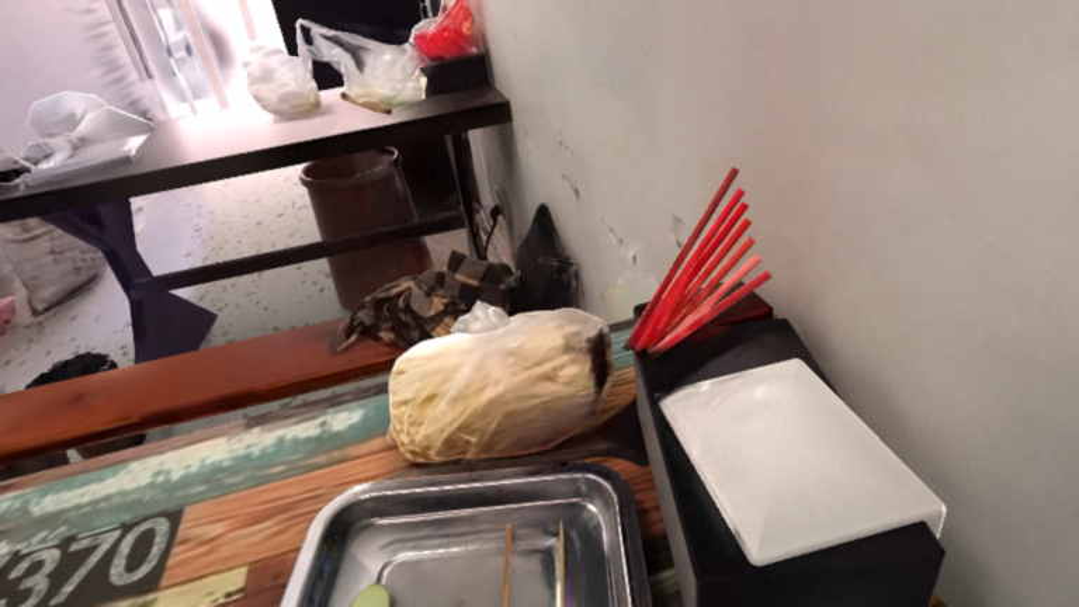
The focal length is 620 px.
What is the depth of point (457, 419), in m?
0.43
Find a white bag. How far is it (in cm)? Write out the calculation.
Location: (266, 77)
Opposite edges: (268, 112), (292, 56)
Apparent span = sqrt((292 - 268)^2 + (112 - 56)^2) = 61 px
Actual span: about 14.8 cm
Distance = focal length * actual span / apparent span = 620 * 14.8 / 61 = 150.4 cm
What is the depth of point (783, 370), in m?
0.39
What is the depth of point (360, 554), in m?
0.40
